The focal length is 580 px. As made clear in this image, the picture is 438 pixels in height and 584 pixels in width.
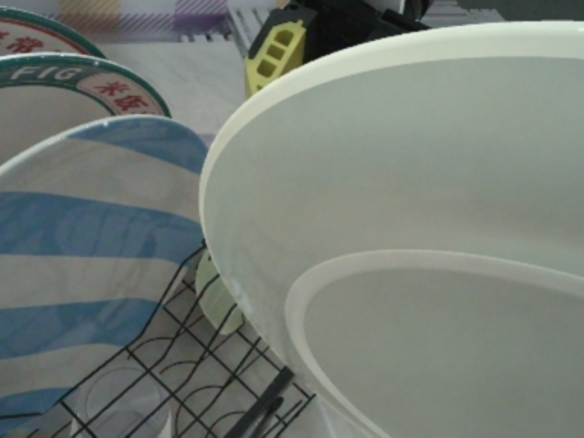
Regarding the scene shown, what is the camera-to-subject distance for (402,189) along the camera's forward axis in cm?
9.1

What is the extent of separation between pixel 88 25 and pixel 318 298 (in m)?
0.904

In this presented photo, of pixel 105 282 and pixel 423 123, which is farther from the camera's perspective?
pixel 105 282

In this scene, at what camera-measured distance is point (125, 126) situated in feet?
0.840

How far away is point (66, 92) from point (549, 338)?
0.255m

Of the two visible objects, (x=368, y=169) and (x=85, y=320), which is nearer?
(x=368, y=169)

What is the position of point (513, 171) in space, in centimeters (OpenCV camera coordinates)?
(3.0, -0.7, 7.8)

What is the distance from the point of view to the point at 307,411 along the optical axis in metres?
0.597

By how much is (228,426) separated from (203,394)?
0.041 meters

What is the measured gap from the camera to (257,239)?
13.1 centimetres

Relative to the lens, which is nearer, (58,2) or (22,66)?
(22,66)

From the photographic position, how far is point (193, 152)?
12.41 inches

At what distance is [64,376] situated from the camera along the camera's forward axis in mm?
355

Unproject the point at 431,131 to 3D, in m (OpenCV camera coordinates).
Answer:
(0.020, -0.013, 0.083)

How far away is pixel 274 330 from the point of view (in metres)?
0.167

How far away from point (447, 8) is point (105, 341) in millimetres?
1035

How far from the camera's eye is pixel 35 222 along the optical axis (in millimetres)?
256
